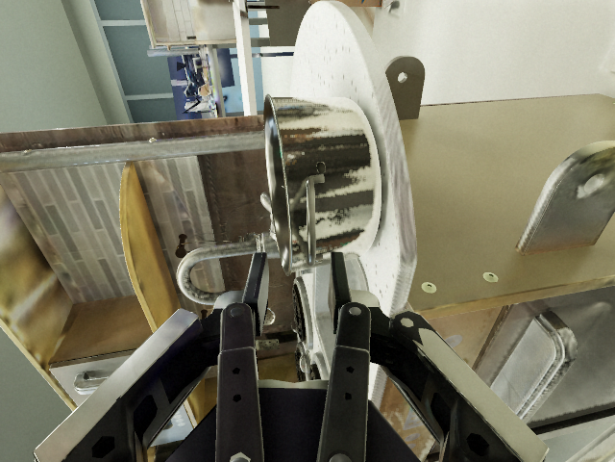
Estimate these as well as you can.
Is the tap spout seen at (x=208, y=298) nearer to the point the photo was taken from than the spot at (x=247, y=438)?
no

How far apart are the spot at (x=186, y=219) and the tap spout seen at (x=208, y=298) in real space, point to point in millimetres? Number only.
143

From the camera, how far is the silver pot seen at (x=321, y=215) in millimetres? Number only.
199

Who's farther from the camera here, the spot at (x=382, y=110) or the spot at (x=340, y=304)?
spot at (x=382, y=110)

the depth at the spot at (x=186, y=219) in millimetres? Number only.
568

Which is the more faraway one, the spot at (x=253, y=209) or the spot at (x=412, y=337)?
spot at (x=253, y=209)

